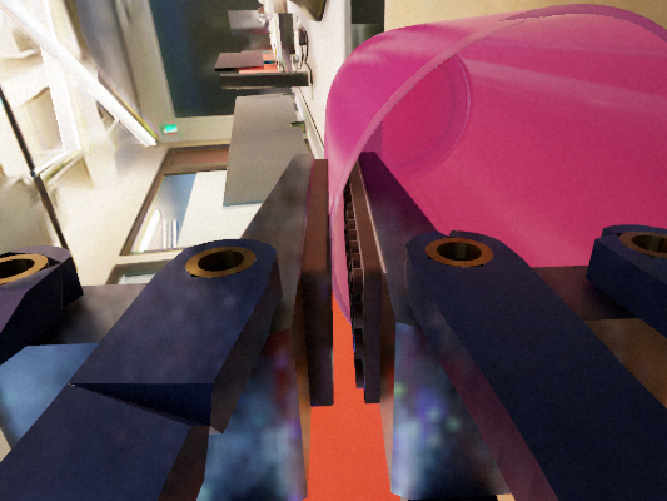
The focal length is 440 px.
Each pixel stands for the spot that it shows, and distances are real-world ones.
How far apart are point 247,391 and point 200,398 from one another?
1.5cm

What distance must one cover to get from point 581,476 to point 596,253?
28 mm

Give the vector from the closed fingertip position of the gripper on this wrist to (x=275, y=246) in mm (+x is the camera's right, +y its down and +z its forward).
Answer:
(-8, 10, -46)

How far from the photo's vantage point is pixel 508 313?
0.099 ft

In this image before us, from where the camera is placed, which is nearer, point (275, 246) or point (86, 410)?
point (86, 410)

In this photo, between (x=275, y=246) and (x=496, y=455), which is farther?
(x=275, y=246)

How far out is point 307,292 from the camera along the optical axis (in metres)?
0.050

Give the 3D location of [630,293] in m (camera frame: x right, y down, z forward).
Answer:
(0.025, 0.004, 0.036)

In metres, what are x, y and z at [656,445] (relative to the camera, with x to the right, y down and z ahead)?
(0.015, 0.009, 0.020)

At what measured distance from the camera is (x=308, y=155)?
0.095 meters

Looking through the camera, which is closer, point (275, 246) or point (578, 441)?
point (578, 441)

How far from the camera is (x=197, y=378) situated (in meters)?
0.026

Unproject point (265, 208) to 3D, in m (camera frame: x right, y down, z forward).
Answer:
(-0.010, -0.006, 0.066)

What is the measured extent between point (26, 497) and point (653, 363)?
0.153 ft

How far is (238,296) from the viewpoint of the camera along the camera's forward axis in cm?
3.4

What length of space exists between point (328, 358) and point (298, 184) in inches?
1.32

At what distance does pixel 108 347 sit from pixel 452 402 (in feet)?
0.095

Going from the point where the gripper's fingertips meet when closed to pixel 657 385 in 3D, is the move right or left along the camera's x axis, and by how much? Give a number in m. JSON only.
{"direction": "right", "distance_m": 0.030}

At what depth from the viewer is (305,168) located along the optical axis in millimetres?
86

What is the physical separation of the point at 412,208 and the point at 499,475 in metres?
0.035

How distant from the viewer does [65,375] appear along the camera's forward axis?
1.52 inches

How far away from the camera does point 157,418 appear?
0.023 metres

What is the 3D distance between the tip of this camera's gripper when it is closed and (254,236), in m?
0.045

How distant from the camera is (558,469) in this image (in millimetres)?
19
